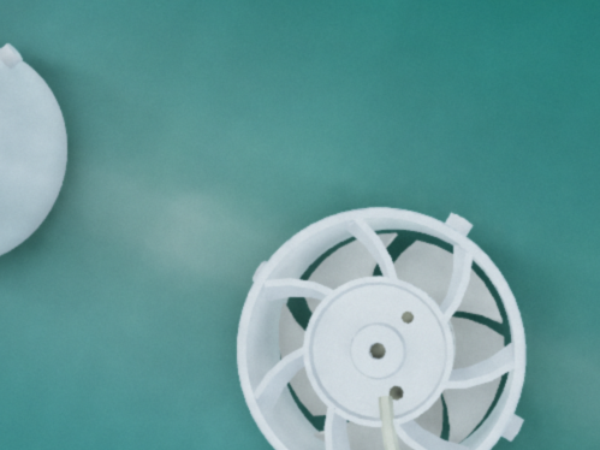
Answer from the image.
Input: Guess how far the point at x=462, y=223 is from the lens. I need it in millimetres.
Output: It's roughly 185 millimetres from the lens.
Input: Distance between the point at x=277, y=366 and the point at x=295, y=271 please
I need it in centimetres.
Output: Roughly 2.9 centimetres in a straight line.
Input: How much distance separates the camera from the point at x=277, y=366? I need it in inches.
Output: 7.0 inches.
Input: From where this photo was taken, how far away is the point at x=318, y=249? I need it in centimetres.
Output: It's about 20.2 centimetres away.
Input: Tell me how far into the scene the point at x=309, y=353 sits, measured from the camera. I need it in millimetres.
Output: Around 177 millimetres.
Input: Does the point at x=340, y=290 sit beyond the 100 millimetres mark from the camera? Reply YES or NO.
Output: YES
